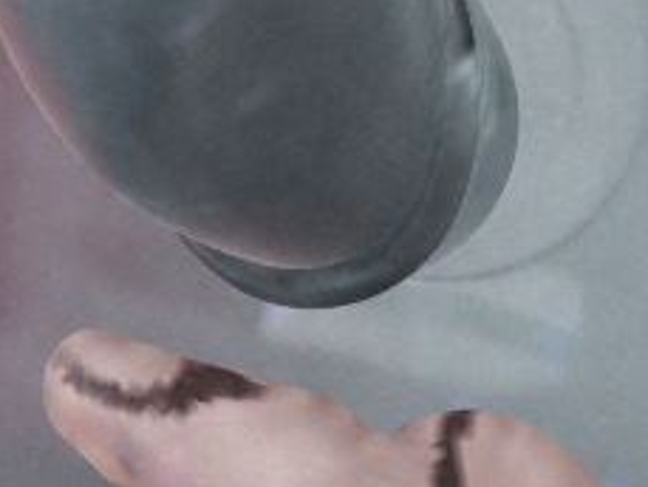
### Along the viewing direction, how far away is the point at (332, 420)?
1) 0.02 m
2) 0.07 m
3) 0.13 m
4) 0.04 m
3

### Distance from camera to the point at (168, 414): does it exceed 0.094 m?
1) Yes
2) No
1

### Depth to the point at (406, 287), please.
1) 0.15 m
2) 0.40 m
3) 0.24 m
4) 0.67 m
3

### In terms of distance to the camera, which is greater: the point at (550, 426) or the point at (125, 369)?
1) the point at (125, 369)
2) the point at (550, 426)
2

### Please report the distance between the lens and the point at (4, 457).
1) 0.24 m
2) 0.11 m
3) 0.16 m
4) 0.37 m
1

### What's the depth of the point at (179, 298) in this frame?
1) 0.14 m
2) 0.25 m
2

### If you stretched a string from the point at (406, 287) straight to the point at (125, 369), how long would it be?
1) 0.24 m
2) 0.03 m
3) 0.06 m
4) 0.12 m
4

